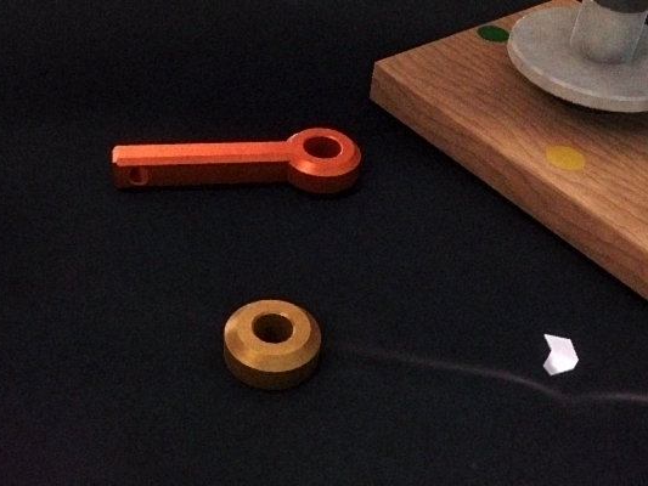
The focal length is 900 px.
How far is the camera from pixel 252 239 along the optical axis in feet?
0.916

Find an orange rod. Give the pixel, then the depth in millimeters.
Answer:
[283,162], 293 millimeters

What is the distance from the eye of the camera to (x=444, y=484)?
0.218 meters

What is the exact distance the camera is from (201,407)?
22.8cm

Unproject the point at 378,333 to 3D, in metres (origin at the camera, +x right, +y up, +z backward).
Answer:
(0.015, -0.026, -0.255)

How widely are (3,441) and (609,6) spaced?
0.227 metres

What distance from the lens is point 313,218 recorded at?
290 millimetres

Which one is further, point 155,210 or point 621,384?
point 155,210

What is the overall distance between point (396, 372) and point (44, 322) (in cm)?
9.6

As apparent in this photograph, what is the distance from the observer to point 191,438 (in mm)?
222

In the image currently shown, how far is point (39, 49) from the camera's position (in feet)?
1.148

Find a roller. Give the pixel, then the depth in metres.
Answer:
(299, 354), 0.230 metres

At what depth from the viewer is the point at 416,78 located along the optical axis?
0.325m

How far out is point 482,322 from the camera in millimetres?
262

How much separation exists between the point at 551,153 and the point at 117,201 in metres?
0.142

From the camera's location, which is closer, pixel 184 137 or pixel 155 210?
pixel 155 210

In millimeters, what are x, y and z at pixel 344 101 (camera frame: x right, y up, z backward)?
(8, 54, -343)

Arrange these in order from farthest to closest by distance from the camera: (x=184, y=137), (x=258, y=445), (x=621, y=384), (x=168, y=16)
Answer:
(x=168, y=16) → (x=184, y=137) → (x=621, y=384) → (x=258, y=445)

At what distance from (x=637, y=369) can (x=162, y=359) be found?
132mm
